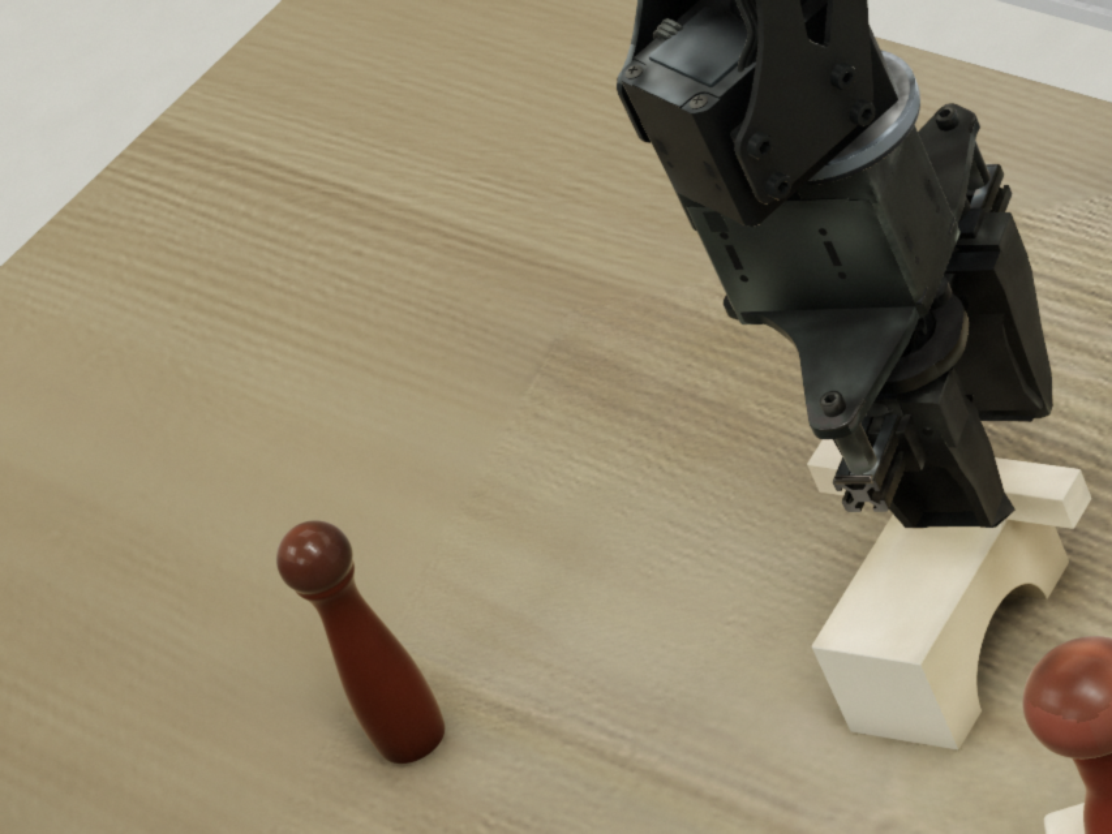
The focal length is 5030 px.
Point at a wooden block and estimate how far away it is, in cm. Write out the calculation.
Location: (897, 602)
Endpoints: (856, 572), (981, 646)
Size in the image = √((981 - 856)² + (646 - 572)²) = 145 px
Actual size ≈ 3.4 cm
Depth = focal length × actual size / size in the image = 5030 × 3.4 / 145 = 117.9 cm
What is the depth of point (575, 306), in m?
1.311
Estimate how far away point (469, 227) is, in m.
1.351
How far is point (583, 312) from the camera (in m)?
1.308
